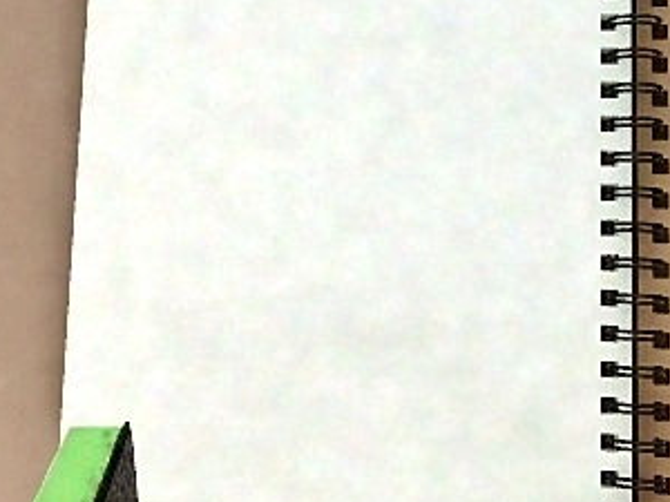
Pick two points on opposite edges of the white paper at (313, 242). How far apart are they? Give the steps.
Actual size ≈ 13.9 cm
Edge pixels: (74, 242), (632, 242)
Apparent size = 632 - 74 = 558 px
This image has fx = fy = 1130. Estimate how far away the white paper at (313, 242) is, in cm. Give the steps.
Depth = focal length × actual size / apparent size = 1130 × 13.9 / 558 = 28.1 cm
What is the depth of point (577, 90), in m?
0.276
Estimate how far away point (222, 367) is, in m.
0.281
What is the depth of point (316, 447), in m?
0.274
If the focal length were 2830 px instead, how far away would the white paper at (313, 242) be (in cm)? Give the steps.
Depth = focal length × actual size / apparent size = 2830 × 13.9 / 558 = 70.5 cm
